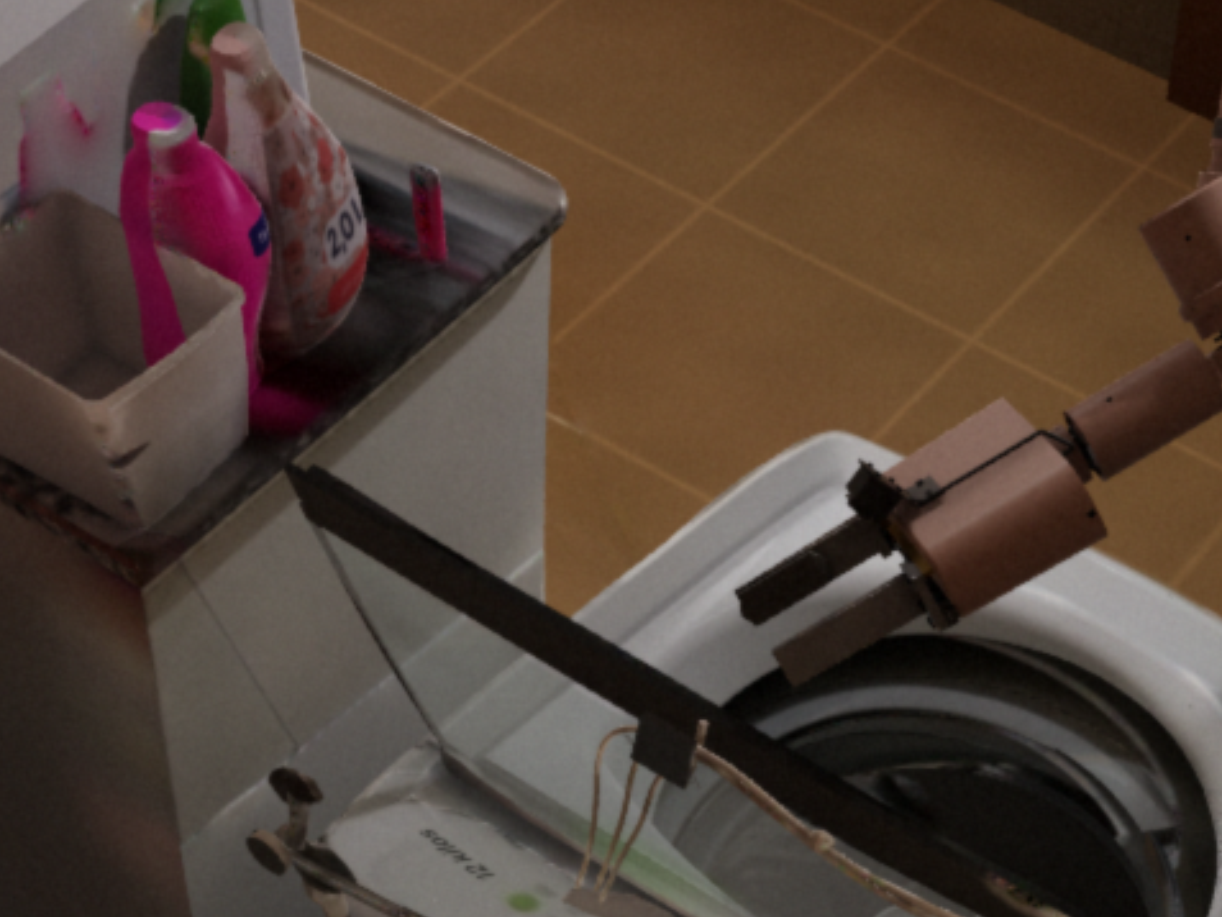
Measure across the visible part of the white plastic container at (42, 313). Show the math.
True span ≈ 14.8 cm
Edge pixels: (20, 466), (132, 269)
Span in pixels = √((132 - 20)² + (466 - 269)²) = 227 px
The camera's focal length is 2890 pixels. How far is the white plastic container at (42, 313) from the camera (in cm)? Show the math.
Depth = focal length × true span / span in pixels = 2890 × 14.8 / 227 = 188.4 cm
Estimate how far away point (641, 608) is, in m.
2.288
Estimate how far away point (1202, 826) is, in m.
2.332
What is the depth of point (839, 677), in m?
2.406
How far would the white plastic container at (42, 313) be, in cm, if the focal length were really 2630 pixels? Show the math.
Depth = focal length × true span / span in pixels = 2630 × 14.8 / 227 = 171.5 cm
